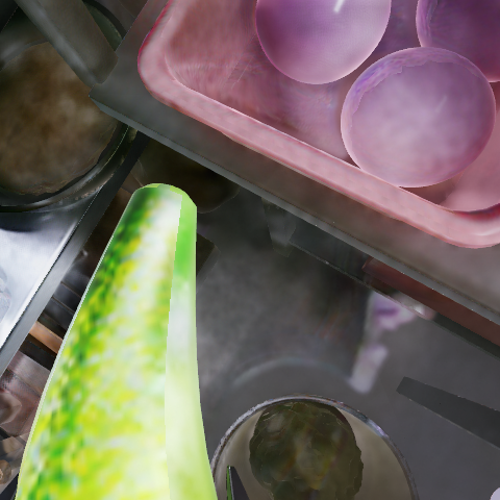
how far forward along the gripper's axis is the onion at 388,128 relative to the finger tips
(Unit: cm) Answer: Around 16.0 cm forward.
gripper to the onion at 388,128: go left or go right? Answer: Confirmed: right.
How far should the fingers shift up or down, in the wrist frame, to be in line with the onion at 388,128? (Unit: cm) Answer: Estimate: 4.2 cm up.
